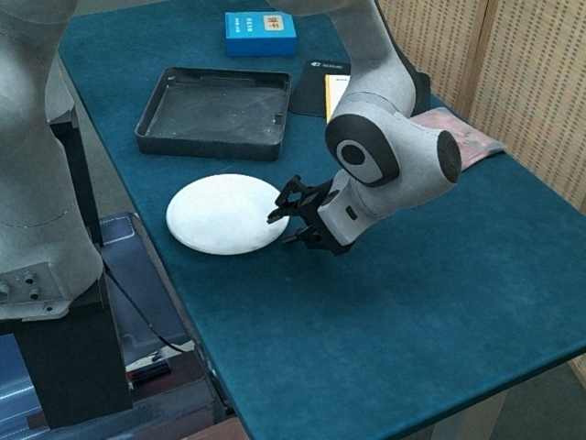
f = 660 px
1. which is deeper the black tray at (222, 129) or the blue cookie box at (276, 27)
blue cookie box
2. What distance separates the surface at (183, 321) from the camera? [metres]
1.43
3. How far back from the lens is the surface at (445, 114)? [metres]
1.38
4. which of the surface at (268, 78) and the surface at (434, 432) does the camera see from farther away
surface at (268, 78)
5. distance the blue cookie box at (276, 27) and the white plate at (236, 204)
[metres]
0.62
6. Could you estimate how far the white plate at (236, 204) is from the camera? [metres]
1.17
7. What's the spatial distance between the surface at (445, 114) and the black tray at (222, 129)? [metres]
0.47
8. What is the distance between the surface at (268, 78) and the surface at (22, 385), measured point to point? [metres]
0.80
